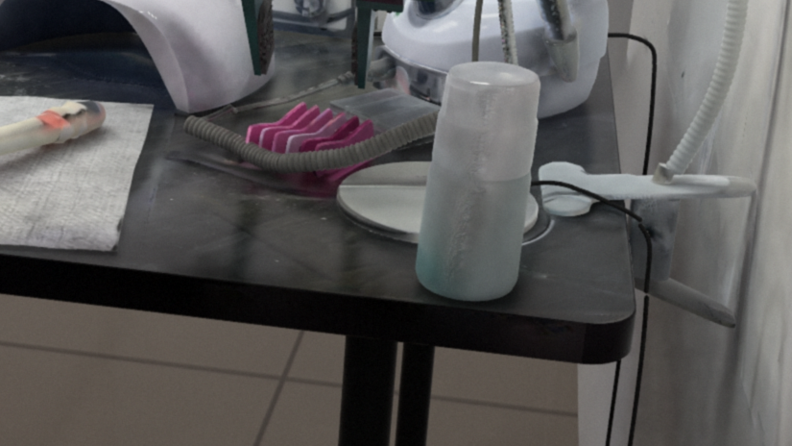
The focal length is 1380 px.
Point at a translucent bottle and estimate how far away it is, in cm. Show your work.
Pixel: (484, 220)
Endpoints: (420, 225), (523, 239)
Size in the image = √((523 − 420)² + (239 − 225)²) = 104 px
Actual size ≈ 4.6 cm
Depth = focal length × actual size / size in the image = 1380 × 4.6 / 104 = 61.0 cm
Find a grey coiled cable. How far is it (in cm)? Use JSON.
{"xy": [195, 126], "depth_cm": 76.7}
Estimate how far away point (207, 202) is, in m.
0.700
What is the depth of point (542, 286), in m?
0.634
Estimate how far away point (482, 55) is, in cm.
83.7
